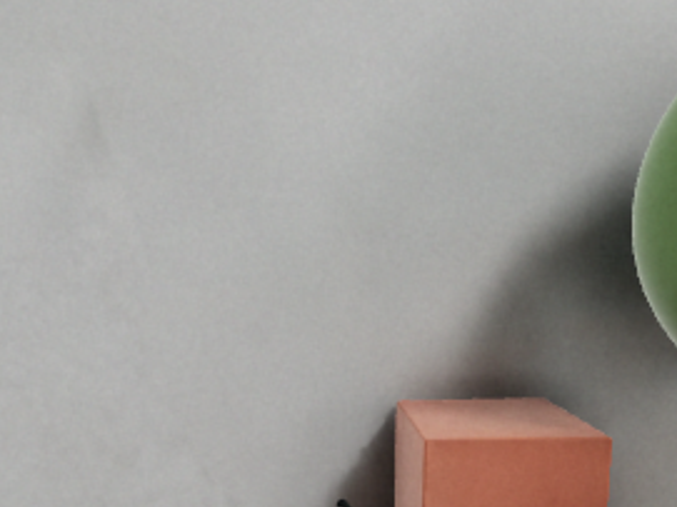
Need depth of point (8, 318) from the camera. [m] about 0.151 m
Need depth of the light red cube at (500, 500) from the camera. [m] about 0.124 m
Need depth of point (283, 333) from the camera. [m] about 0.156 m
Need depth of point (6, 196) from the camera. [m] about 0.151 m
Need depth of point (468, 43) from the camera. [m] about 0.160 m
